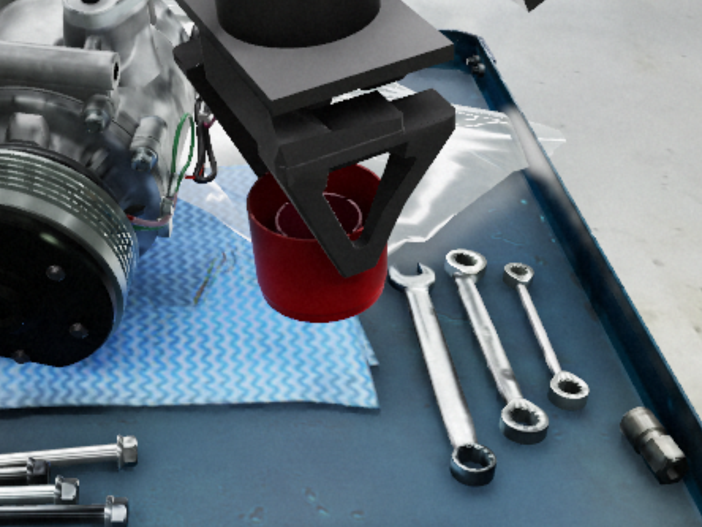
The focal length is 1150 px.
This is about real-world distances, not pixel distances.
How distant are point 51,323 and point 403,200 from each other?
183 millimetres

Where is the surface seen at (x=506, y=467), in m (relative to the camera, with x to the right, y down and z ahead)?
(0.070, 0.091, 0.513)

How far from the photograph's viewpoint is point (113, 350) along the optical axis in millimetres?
554

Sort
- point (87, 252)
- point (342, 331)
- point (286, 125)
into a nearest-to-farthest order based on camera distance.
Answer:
point (286, 125)
point (87, 252)
point (342, 331)

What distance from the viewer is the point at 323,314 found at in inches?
17.90

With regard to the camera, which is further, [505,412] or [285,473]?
[505,412]

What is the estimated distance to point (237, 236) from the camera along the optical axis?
25.77 inches

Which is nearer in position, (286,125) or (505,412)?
(286,125)

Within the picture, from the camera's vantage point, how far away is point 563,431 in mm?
539

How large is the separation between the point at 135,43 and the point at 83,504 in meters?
0.209

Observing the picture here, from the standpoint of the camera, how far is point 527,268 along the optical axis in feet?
2.133

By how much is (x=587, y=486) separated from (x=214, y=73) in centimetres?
24.7

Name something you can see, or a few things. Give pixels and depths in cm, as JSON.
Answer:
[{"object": "silver combination wrench", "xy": [471, 477], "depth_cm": 49.6}, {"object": "long steel bolt", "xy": [43, 477], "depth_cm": 46.7}]

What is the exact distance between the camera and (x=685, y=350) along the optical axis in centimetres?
199.4

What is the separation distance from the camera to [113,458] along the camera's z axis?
1.590 feet

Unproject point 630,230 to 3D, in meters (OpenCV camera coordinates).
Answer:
(0.577, -0.069, 2.355)

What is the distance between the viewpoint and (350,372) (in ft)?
1.828

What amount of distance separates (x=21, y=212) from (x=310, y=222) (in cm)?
13.9
